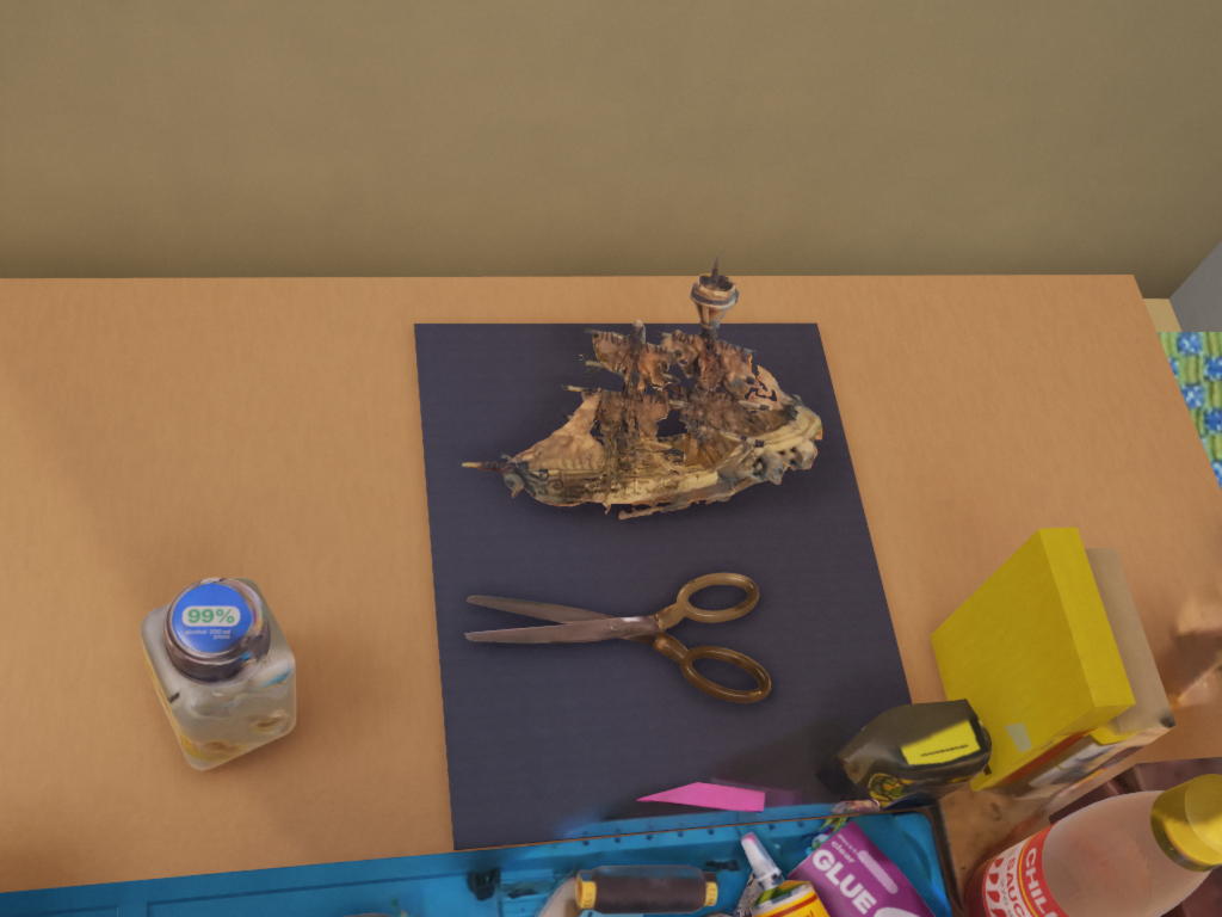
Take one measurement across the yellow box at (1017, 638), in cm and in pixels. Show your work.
True size ≈ 8.9 cm
Endpoints: (995, 570), (1056, 755)
Apparent size = √((1056 - 995)² + (755 - 570)²) = 195 px
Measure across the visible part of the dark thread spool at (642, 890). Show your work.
True size ≈ 6.5 cm
Endpoints: (575, 890), (718, 890)
Apparent size = 718 - 575 = 143 px
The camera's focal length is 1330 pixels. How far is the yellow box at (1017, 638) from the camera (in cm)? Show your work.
Distance from the camera = focal length × true size / apparent size = 1330 × 8.9 / 195 = 60.7 cm
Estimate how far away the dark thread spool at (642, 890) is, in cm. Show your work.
Distance from the camera = focal length × true size / apparent size = 1330 × 6.5 / 143 = 60.5 cm
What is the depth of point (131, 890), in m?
0.57
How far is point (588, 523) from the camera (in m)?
0.70
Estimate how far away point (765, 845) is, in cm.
63.0
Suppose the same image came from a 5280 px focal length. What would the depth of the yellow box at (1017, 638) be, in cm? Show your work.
Distance from the camera = focal length × true size / apparent size = 5280 × 8.9 / 195 = 241.0 cm
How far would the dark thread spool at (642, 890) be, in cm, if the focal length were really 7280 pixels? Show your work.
Distance from the camera = focal length × true size / apparent size = 7280 × 6.5 / 143 = 330.9 cm
